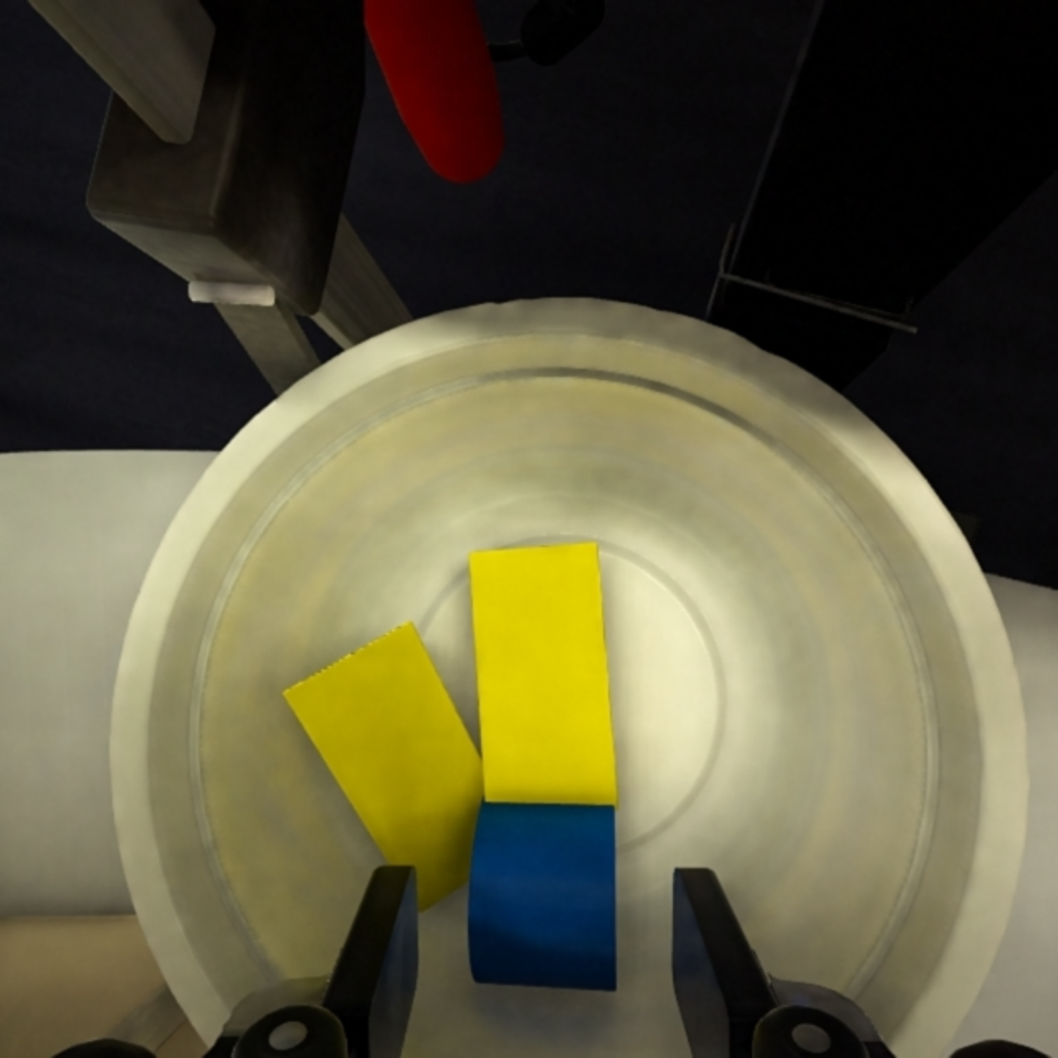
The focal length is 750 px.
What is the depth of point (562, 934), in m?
0.150
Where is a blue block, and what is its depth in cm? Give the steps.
Position in the image: (534, 934)
Edges: (469, 888), (616, 897)
Span in pixels = √((616 - 469)² + (897 - 888)²) = 147 px
True span ≈ 3.0 cm
Depth = focal length × true span / span in pixels = 750 × 3.0 / 147 = 15.3 cm
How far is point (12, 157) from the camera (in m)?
1.069
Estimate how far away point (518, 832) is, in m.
0.160
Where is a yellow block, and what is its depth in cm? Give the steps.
Position in the image: (541, 744)
Edges: (532, 547), (551, 803)
Span in pixels = √((551 - 532)² + (803 - 547)²) = 257 px
True span ≈ 5.7 cm
Depth = focal length × true span / span in pixels = 750 × 5.7 / 257 = 16.6 cm
